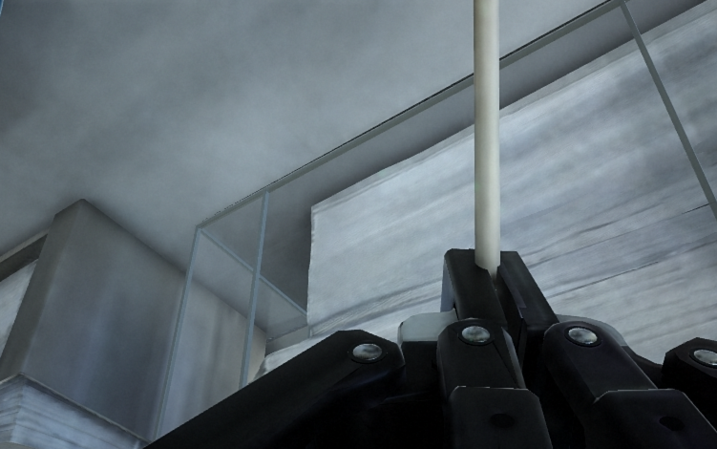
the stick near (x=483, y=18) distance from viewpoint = 169 millimetres.
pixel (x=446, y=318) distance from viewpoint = 140 millimetres.
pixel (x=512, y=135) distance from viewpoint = 354 millimetres.
